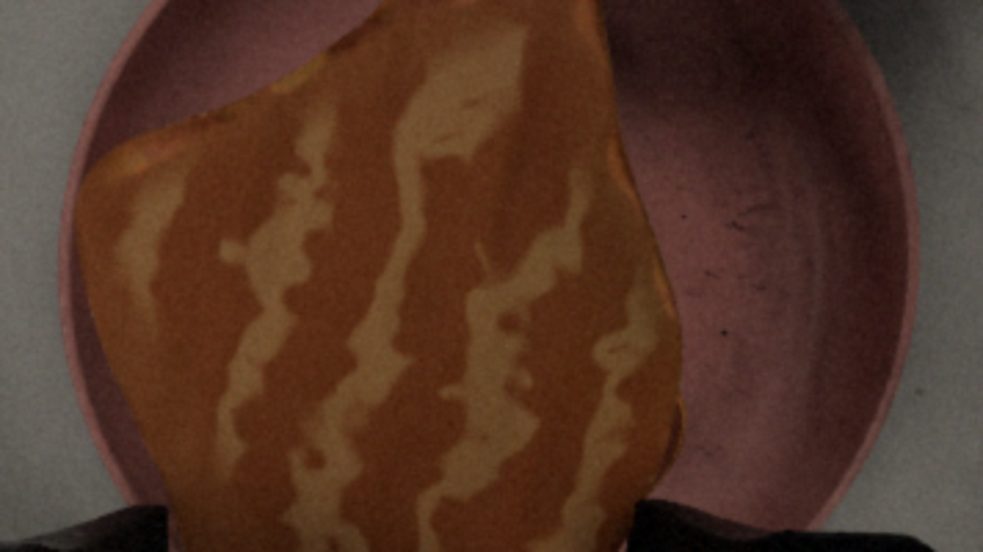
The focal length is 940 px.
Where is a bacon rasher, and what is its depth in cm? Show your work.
Position in the image: (479, 263)
Edges: (102, 349), (651, 221)
Apparent span = sqrt((651 - 102)**2 + (349 - 221)**2) = 564 px
Real span ~ 10.6 cm
Depth = focal length * real span / apparent span = 940 * 10.6 / 564 = 17.7 cm
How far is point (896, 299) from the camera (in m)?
0.232
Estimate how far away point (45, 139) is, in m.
0.255
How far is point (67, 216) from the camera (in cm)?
22.3
